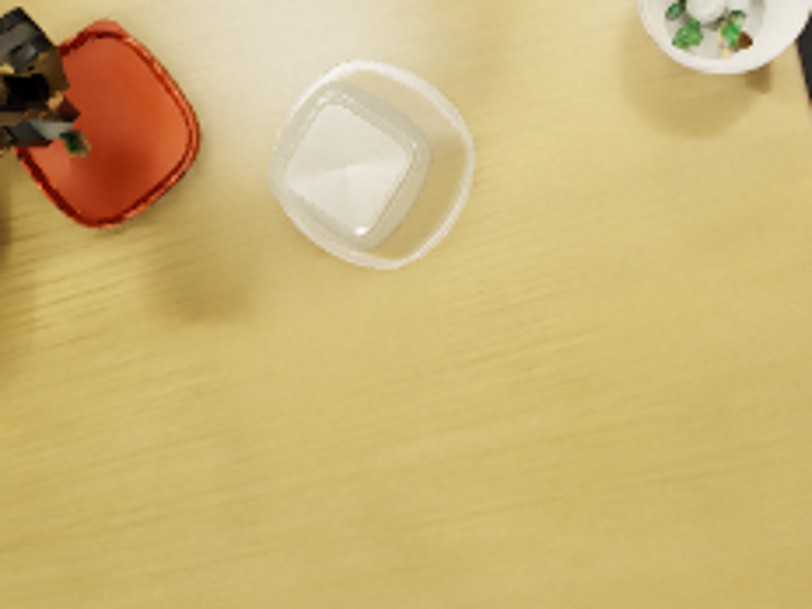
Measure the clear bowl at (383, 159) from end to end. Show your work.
True size ≈ 12.6 cm
Opposite edges: (301, 91), (444, 234)
Size in the image = sqrt((444 - 301)^2 + (234 - 91)^2) = 202 px
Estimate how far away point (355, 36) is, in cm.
66.1
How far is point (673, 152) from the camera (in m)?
0.648
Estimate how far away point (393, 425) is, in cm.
68.7
